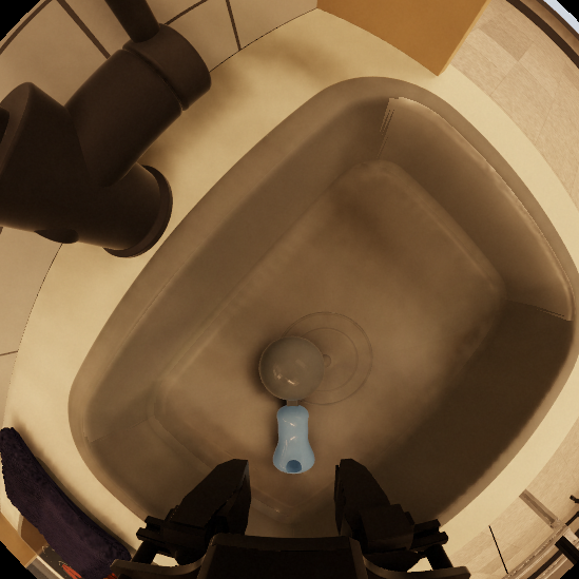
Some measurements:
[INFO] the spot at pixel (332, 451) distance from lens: 0.148 m.
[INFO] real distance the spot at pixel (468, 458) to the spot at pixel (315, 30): 0.223 m.
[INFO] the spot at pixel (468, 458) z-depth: 0.093 m.
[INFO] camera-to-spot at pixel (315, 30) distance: 0.086 m.
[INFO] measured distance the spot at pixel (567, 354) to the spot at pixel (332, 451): 0.149 m.
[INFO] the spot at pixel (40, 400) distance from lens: 0.092 m.
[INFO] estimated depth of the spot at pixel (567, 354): 0.077 m.
